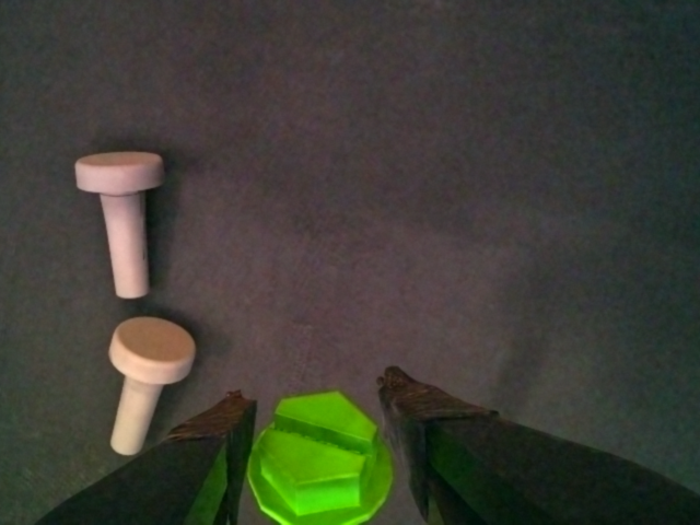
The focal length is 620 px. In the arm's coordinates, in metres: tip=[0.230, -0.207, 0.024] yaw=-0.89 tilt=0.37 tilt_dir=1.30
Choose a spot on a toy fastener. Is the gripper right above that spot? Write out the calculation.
Toy fastener: at (96, 174)
Going straight down, the gripper lands at: (356, 308)
Offset right in the picture ≈ -0.088 m
Offset up in the picture ≈ 0.057 m
Picture right, in the arm's axes = (cos(yaw), sin(yaw)) = (cos(-0.89), sin(-0.89)) = (0.629, -0.777)
Picture up, in the arm's axes = (-sin(yaw), cos(yaw)) = (0.777, 0.629)
Move = offset right × picture right + offset up × picture up = -0.088 × (0.629, -0.777) + 0.057 × (0.777, 0.629) = (-0.011, 0.104) m
New position = tip + move = (0.230, -0.207) + (-0.011, 0.104) = (0.219, -0.103) m
Distance to move = √((-0.011)² + 0.104²) = 0.105 m
Lined up (within 0.02 m)? 0.105 ≥ 0.02, so no
